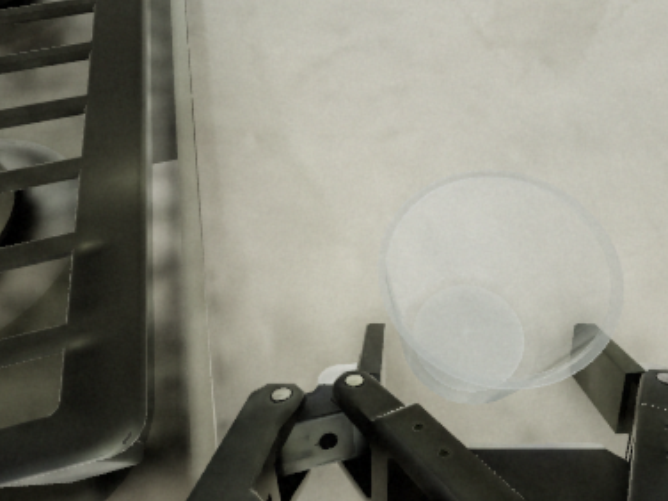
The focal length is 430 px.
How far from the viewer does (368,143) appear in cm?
22.9

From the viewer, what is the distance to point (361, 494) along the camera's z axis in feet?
0.348

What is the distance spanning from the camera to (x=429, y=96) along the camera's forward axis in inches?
9.47

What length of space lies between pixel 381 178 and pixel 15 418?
193 mm

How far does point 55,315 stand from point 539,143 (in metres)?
0.255

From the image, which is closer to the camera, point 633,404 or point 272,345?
point 633,404

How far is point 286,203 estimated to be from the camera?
0.217 m

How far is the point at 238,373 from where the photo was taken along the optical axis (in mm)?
178

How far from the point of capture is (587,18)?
0.843ft

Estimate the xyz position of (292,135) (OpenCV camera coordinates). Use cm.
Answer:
(-1.9, -6.1, 23.9)

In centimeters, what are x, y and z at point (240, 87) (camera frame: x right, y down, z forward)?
(-5.0, -9.3, 26.2)

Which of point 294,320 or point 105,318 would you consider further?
point 294,320

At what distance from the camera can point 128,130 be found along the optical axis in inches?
7.34

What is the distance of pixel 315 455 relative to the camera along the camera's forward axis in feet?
0.367

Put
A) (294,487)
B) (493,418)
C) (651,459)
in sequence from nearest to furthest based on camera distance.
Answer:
(651,459) → (294,487) → (493,418)

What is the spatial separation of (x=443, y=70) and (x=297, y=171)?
0.108 m

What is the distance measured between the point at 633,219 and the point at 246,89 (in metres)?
0.219
